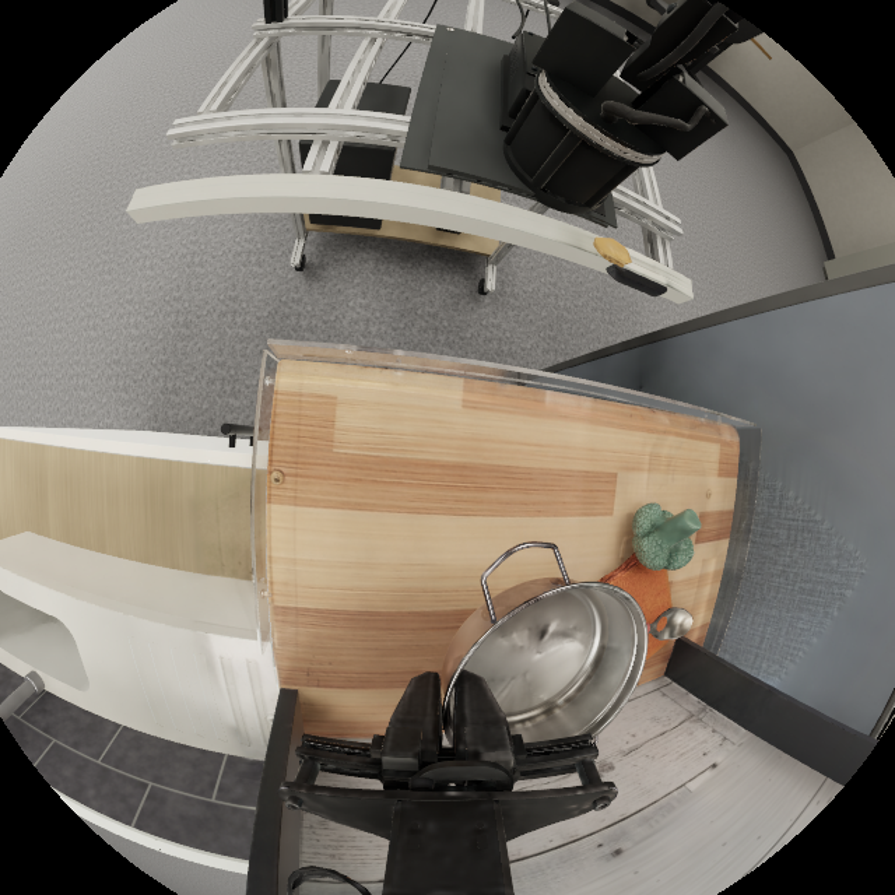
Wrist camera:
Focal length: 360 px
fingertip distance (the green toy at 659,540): 17 cm
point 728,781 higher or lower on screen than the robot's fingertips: Lower
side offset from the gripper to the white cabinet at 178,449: Left by 24 cm
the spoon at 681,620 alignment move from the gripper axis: Right by 20 cm; down by 5 cm
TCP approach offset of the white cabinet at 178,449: 14 cm
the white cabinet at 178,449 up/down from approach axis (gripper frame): Up by 10 cm
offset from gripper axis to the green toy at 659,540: Right by 14 cm; up by 4 cm
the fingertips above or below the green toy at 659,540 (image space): Below
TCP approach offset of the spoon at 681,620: 11 cm
